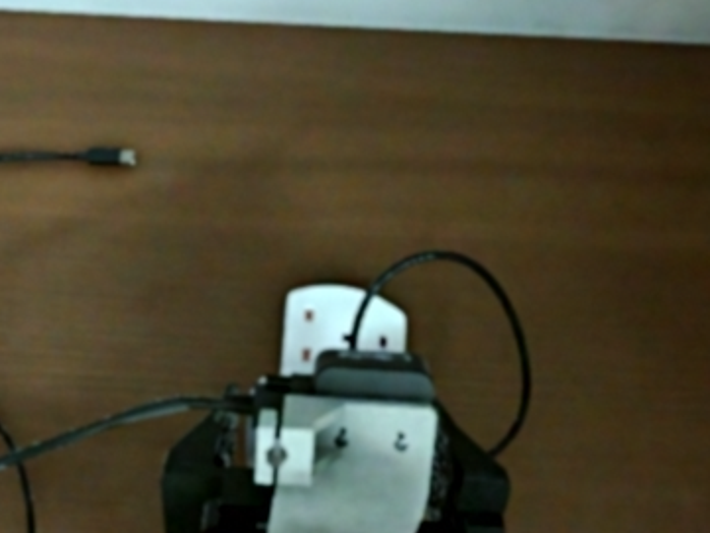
the point at (650, 396) camera range: 49 cm.
closer to camera (the point at (604, 217) vs the point at (59, 488)): The point at (59, 488).
depth reading for the point at (636, 105): 56 cm.
